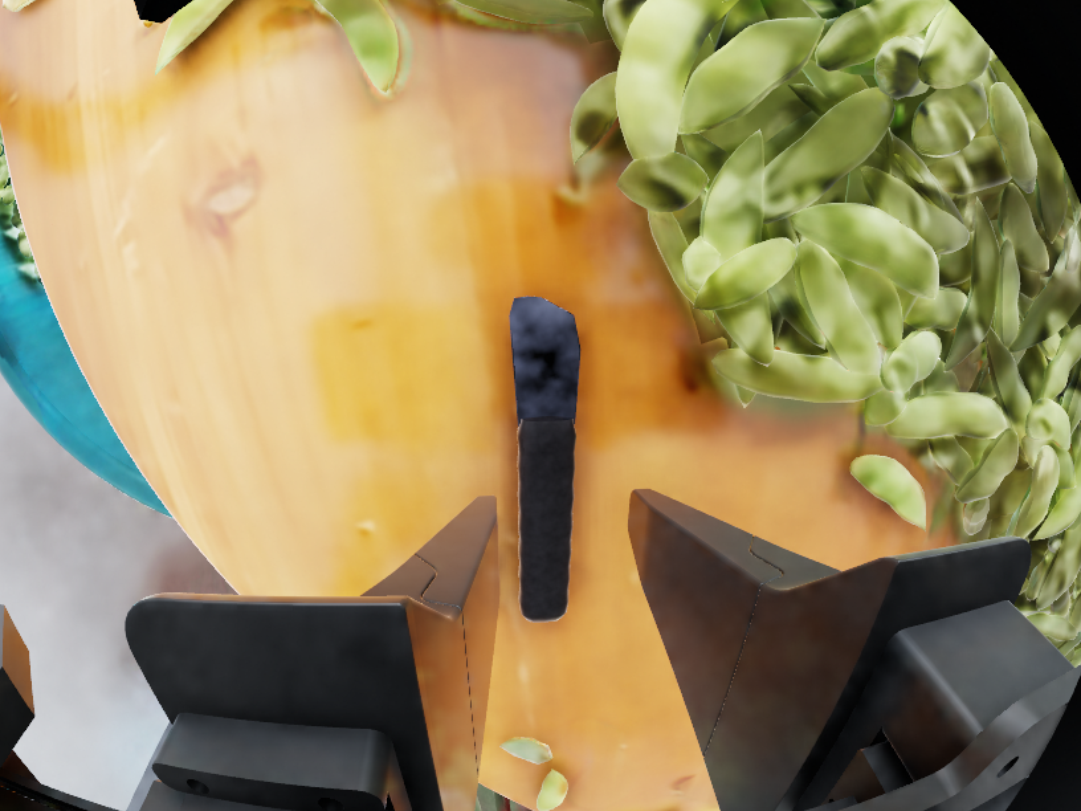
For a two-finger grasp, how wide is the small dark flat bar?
0.5 inches
